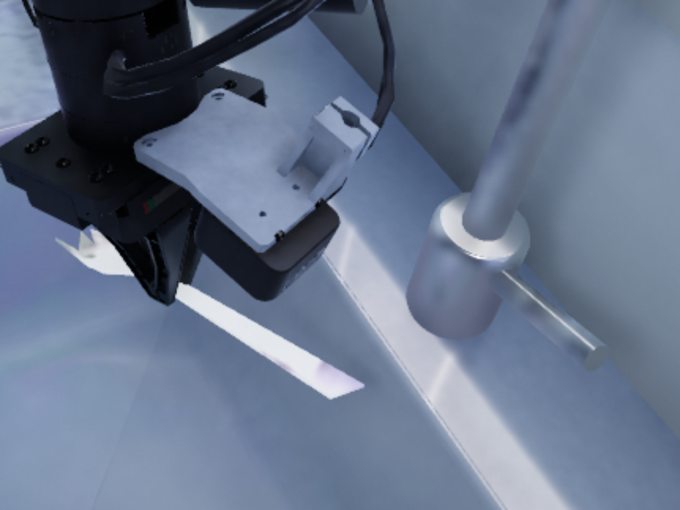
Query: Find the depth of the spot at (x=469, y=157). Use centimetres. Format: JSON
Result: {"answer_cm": 46.9}
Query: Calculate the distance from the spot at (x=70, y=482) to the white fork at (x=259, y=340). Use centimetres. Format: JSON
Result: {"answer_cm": 19.5}
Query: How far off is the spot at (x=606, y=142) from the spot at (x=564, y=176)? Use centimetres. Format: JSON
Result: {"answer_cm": 3.2}
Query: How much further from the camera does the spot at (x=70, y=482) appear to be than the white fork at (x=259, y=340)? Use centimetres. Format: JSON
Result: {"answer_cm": 10.9}
